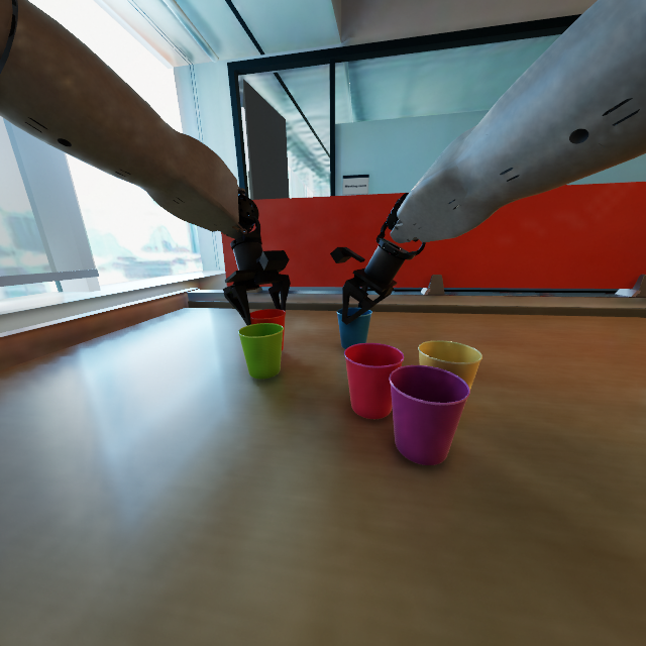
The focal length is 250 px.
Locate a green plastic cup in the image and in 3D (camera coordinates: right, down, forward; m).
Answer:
(258, 347), at (-0.103, 0.040, 0.404)

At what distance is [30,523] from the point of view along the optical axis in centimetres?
20.8

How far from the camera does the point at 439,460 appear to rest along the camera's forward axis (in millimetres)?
253

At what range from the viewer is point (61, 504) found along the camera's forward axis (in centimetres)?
22.4

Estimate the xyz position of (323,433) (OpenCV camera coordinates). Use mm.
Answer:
(1, 133, 304)

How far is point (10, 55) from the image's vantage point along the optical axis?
0.662ft

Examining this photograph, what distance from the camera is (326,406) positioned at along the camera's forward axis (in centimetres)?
35.6

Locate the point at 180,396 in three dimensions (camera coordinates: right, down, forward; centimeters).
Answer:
(-21.9, 11.2, 38.7)

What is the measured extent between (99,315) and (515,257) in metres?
1.235

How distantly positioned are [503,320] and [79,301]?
6.124 ft

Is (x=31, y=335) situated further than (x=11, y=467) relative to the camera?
Yes

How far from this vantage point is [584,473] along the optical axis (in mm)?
245

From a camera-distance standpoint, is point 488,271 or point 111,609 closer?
point 111,609

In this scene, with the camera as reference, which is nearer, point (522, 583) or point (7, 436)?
point (522, 583)

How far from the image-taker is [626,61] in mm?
143

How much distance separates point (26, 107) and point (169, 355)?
41.2 cm

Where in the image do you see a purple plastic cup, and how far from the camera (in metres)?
(418, 418), 0.235 metres

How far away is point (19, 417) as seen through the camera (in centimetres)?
34.3

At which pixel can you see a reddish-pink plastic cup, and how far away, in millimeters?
(365,396), 312 millimeters

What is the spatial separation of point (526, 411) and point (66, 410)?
63.8 centimetres
